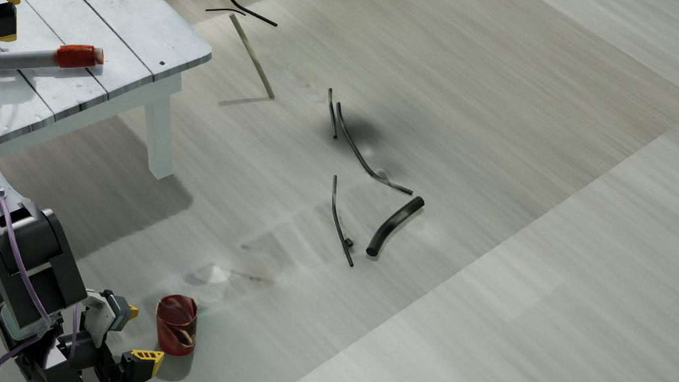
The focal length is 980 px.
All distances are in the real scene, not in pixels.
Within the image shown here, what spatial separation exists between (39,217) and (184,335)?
446 millimetres

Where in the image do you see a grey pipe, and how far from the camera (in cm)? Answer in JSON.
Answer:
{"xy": [87, 60], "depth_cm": 165.5}

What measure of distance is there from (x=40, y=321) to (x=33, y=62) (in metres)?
0.556

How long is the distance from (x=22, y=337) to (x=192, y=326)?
302 millimetres

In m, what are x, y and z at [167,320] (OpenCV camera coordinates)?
(-0.289, 0.217, 1.641)

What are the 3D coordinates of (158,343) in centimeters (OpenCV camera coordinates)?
(-30.1, 25.4, 162.7)

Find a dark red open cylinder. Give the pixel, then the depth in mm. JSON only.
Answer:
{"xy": [173, 334], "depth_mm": 1583}

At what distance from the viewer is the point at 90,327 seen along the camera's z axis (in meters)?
1.478

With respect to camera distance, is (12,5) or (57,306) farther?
(12,5)

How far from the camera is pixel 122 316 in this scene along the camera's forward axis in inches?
57.03

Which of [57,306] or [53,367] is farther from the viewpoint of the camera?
[53,367]

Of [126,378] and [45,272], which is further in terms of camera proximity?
[126,378]

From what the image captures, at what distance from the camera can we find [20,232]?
1186 millimetres

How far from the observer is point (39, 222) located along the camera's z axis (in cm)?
119.9

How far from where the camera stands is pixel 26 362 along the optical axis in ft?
4.632

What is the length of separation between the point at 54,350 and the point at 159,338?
0.242 m

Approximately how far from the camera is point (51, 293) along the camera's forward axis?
1.239 meters

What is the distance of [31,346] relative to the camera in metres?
1.417

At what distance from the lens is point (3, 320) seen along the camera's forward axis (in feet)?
4.536
